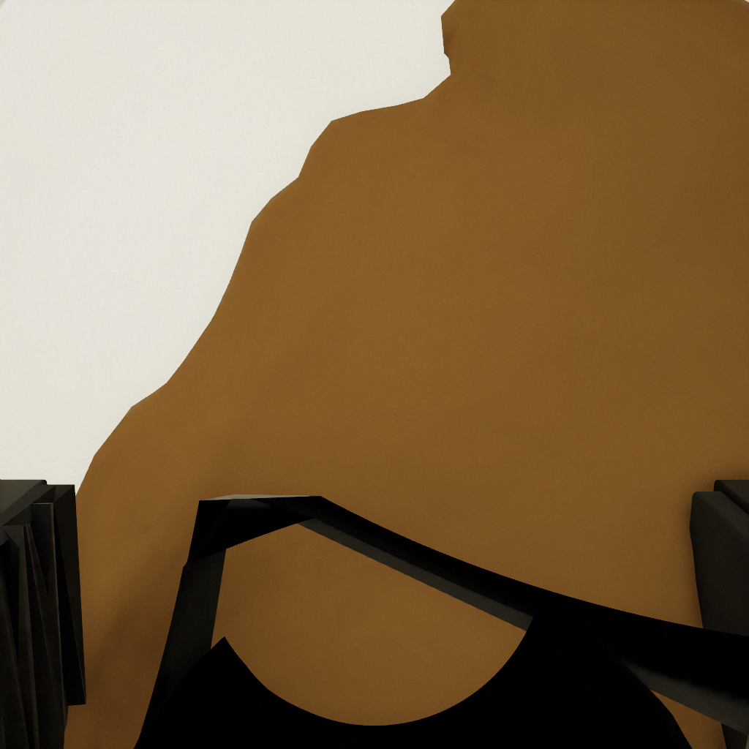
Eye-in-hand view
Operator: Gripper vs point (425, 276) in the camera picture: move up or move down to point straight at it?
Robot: up
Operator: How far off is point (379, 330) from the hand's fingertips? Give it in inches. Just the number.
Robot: 1.5
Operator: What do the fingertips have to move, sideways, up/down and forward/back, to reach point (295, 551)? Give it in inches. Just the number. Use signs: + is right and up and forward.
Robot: (-0.4, 0.0, 0.4)
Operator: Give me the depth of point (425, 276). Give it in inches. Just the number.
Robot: 4.8
